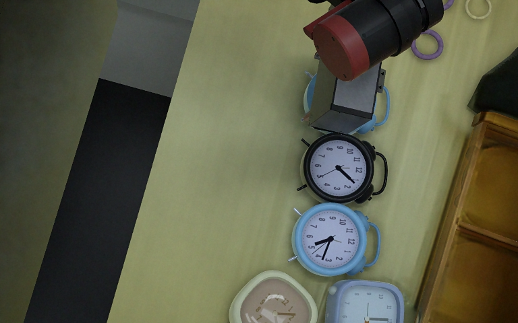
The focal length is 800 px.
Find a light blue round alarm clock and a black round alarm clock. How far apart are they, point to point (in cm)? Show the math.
Light blue round alarm clock: pixel (338, 235), depth ~ 96.8 cm
Black round alarm clock: pixel (325, 173), depth ~ 97.9 cm
Difference in the image plane ~ 7.5 cm
Depth difference = 97.9 - 96.8 = 1.1 cm
Straight-line distance = sqrt(difference in the image plane**2 + depth difference**2) = sqrt(7.5**2 + 1.1**2) = 7.6 cm
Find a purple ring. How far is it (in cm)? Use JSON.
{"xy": [429, 56], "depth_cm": 104.4}
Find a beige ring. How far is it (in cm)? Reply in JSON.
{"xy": [467, 1], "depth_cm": 106.5}
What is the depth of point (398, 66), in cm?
104.5
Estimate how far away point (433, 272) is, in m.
0.98
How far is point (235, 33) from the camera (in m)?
1.03
